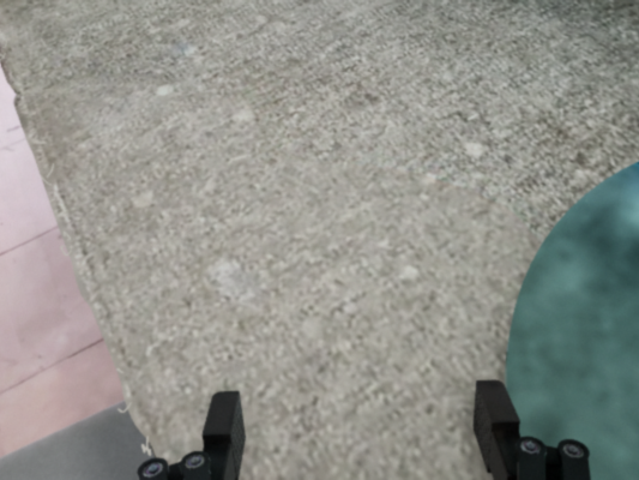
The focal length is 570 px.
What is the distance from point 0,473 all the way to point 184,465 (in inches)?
28.05

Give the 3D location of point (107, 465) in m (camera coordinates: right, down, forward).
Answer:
(-0.258, 0.274, 0.705)

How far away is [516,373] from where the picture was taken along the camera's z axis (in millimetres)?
169

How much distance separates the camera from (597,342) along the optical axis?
0.171m

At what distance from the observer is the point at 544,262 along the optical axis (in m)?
0.187

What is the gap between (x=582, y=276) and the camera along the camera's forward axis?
18.3cm

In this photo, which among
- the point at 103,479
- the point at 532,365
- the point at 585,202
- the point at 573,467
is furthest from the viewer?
the point at 103,479

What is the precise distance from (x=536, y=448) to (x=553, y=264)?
0.217 ft

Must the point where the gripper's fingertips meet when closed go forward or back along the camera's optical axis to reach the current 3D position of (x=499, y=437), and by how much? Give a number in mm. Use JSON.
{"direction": "back", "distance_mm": 20}

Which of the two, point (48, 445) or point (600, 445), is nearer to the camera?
point (600, 445)

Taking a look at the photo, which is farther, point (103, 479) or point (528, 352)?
point (103, 479)

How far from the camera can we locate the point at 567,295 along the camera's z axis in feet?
0.590

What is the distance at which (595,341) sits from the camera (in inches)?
6.73

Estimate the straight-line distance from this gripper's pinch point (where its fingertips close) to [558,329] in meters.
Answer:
0.067

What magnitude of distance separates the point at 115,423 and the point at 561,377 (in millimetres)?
681

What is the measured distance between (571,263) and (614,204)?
3.0 centimetres

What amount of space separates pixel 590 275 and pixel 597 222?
21mm

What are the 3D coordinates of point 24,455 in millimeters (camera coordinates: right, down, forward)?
(-368, 269, 726)

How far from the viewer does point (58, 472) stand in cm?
70.8

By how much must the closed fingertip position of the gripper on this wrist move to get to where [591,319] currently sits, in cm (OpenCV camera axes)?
(7.3, -2.7, 0.5)

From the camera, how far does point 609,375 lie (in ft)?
0.542

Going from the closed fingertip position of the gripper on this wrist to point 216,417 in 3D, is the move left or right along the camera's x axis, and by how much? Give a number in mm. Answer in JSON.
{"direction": "left", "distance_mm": 40}

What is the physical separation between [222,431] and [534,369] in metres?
0.092

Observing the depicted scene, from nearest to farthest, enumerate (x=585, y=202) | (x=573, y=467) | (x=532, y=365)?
(x=573, y=467) → (x=532, y=365) → (x=585, y=202)

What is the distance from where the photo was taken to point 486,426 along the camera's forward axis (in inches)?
6.20

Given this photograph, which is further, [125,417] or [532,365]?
[125,417]

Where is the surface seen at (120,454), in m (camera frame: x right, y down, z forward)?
(-0.244, 0.263, 0.710)
